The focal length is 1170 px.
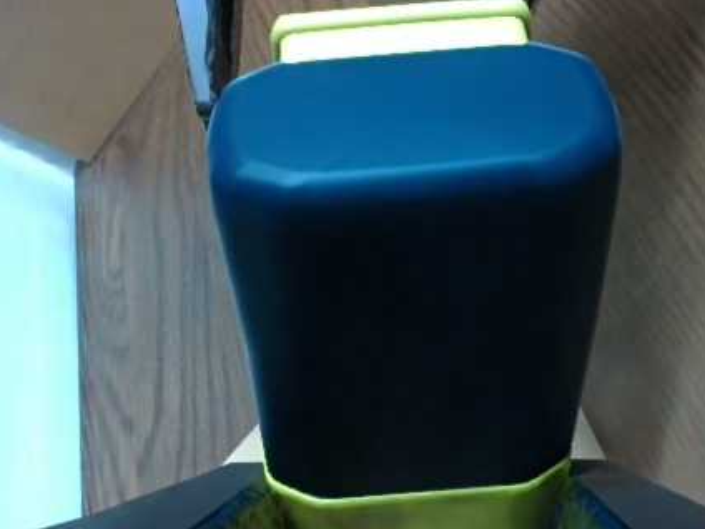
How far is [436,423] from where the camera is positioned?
81 millimetres

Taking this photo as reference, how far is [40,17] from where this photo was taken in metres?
0.977

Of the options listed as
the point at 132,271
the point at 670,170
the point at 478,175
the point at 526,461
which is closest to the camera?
the point at 478,175

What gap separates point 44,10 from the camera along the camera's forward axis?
97.4cm

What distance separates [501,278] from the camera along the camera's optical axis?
6.9 cm

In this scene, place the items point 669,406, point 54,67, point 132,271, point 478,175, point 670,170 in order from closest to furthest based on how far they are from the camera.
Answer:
1. point 478,175
2. point 669,406
3. point 670,170
4. point 132,271
5. point 54,67

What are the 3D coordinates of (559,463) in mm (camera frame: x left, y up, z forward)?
(-16, -15, 89)

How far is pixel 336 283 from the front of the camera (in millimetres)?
68

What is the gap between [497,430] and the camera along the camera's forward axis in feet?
0.269

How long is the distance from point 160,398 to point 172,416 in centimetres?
2.7

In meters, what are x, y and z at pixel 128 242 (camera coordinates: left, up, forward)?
(0.172, 0.017, 0.916)

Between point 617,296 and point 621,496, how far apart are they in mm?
401

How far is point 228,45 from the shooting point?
0.798ft

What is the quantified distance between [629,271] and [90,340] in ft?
1.735

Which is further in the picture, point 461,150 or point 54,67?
point 54,67

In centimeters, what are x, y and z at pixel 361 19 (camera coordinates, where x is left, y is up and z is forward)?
(-0.1, 1.5, 7.2)

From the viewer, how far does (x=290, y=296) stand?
0.227 ft

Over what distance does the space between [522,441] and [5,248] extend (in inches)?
35.56

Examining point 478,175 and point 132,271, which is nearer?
point 478,175

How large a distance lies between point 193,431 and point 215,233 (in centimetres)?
14.9

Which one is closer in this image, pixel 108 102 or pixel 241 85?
pixel 241 85

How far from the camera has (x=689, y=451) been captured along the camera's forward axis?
41.2cm

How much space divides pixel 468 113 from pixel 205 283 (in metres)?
0.721
